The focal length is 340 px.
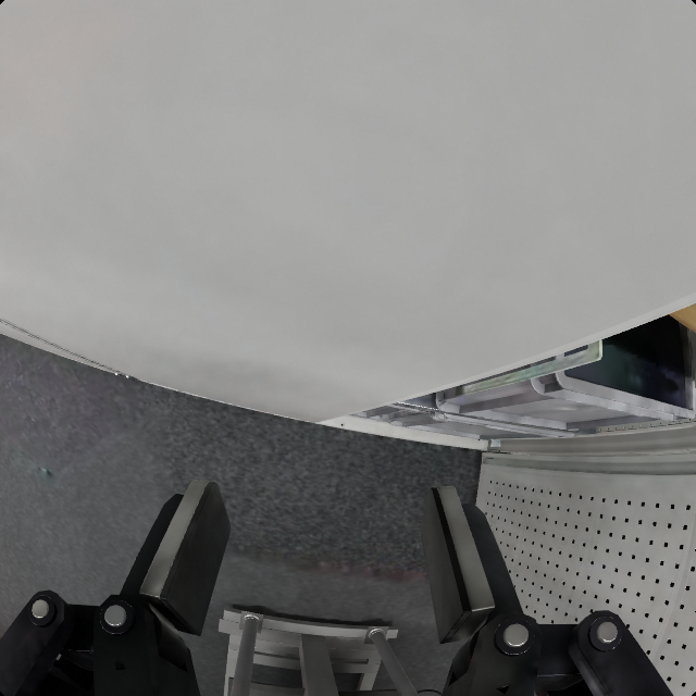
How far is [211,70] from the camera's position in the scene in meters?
0.029

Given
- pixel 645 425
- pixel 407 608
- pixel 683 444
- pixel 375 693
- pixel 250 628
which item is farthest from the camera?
pixel 407 608

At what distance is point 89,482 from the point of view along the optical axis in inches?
35.14

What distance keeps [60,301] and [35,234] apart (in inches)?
4.54

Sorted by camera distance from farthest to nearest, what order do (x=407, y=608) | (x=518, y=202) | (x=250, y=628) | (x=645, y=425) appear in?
(x=407, y=608) > (x=250, y=628) > (x=645, y=425) > (x=518, y=202)

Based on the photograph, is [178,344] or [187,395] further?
[187,395]

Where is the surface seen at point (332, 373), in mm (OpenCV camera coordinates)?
(-9, 15, 199)

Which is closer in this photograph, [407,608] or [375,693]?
[375,693]

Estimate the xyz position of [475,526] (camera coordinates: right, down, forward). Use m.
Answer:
(0.030, 0.042, 0.068)

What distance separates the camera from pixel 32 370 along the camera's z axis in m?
0.929

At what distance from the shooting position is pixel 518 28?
0.019 m

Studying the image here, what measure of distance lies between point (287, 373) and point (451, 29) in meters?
0.220

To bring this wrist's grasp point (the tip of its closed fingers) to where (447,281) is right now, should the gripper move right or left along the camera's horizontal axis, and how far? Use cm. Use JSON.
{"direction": "right", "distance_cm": 2.9}

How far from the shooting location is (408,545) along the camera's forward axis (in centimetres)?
104.5

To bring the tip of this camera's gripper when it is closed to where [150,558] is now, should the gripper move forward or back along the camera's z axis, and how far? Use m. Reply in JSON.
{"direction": "back", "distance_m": 0.031}

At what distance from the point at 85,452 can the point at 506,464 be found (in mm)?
1476

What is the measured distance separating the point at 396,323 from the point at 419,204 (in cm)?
5.5

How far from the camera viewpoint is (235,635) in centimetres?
79.8

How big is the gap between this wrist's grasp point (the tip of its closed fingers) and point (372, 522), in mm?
1113

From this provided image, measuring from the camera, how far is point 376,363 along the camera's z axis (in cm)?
15.5

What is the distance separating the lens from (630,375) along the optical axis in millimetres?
338

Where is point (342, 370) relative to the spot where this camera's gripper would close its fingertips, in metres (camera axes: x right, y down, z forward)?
(0.003, -0.030, 0.097)

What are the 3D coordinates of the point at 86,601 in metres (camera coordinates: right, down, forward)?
(-1.015, 0.985, 0.752)

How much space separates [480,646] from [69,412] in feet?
4.590

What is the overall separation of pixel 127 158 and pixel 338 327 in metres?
0.084

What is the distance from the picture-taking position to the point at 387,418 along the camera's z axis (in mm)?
1056

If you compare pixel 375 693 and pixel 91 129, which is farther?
pixel 375 693
